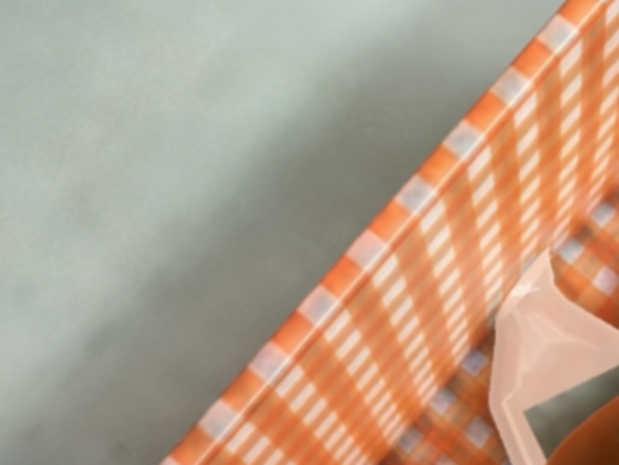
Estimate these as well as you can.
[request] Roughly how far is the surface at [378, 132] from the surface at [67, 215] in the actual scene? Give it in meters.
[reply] Straight line: 0.071 m.
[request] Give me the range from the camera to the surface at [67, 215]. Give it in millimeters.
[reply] Roughly 293 mm.
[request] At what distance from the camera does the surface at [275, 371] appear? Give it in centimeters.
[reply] Roughly 18.6 cm from the viewpoint.
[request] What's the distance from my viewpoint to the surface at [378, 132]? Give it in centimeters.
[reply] Its depth is about 29.6 cm.
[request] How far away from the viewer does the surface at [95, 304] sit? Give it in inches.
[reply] Roughly 11.4 in from the viewpoint.
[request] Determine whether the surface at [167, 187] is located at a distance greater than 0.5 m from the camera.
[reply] nope
